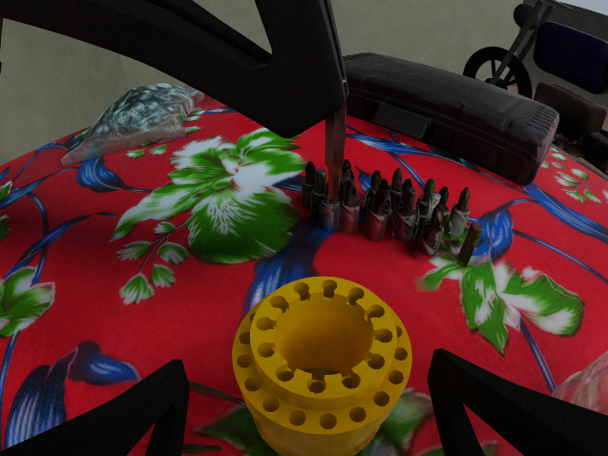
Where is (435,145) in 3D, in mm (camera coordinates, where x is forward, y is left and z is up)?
(280, -113, 72)

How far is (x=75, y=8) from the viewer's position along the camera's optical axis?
0.149 feet

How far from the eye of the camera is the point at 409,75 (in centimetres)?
31.0

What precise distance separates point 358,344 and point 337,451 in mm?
35

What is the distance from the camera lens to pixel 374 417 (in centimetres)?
7.5

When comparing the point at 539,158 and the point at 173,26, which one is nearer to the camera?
the point at 173,26

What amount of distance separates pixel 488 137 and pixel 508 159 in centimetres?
2.3

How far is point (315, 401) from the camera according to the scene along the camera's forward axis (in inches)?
2.87

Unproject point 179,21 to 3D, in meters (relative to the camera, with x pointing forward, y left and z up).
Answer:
(0.056, 0.023, 0.040)

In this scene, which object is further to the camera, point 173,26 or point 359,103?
point 359,103

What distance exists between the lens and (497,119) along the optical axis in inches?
9.11

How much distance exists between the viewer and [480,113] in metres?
0.24

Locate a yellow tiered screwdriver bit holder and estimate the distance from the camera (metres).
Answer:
(331, 383), 0.075 metres

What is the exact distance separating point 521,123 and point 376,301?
0.23 metres

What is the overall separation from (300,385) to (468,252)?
0.427 feet

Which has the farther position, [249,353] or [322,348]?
[322,348]

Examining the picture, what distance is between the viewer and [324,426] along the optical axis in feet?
0.27

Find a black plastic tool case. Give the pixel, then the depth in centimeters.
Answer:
(389, 94), 28.8 centimeters

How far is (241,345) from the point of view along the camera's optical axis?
0.09 meters
